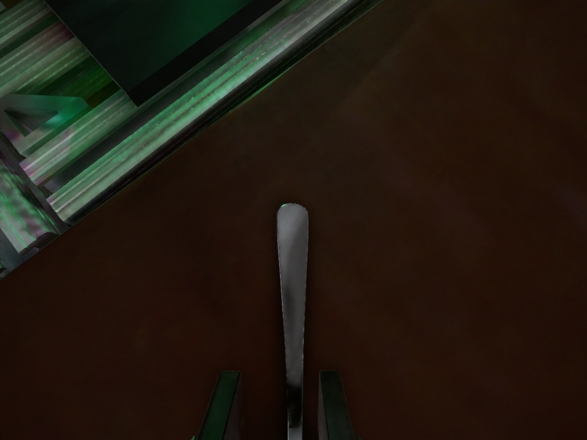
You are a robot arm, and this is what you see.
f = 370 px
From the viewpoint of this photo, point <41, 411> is 13.7 centimeters away.
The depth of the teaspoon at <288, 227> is 14.9 centimeters.
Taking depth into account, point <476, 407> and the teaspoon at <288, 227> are 9.7 centimeters apart.
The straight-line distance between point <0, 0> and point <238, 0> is 17.8 centimeters.
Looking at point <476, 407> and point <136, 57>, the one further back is point <136, 57>.
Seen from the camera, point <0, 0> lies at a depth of 23.4 centimeters.
